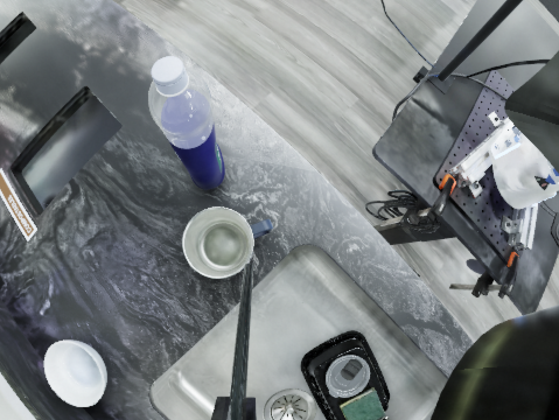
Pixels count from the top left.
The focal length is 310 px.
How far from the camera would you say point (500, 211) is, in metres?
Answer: The camera is 0.587 metres from point (500, 211).
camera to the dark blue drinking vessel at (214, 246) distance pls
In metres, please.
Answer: It's about 0.451 metres away.
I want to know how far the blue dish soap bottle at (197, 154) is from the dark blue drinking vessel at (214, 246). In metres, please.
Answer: It comes to 0.168 metres.
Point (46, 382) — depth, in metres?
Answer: 0.364 metres.
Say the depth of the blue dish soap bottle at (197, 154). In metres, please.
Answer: Depth: 0.329 metres.
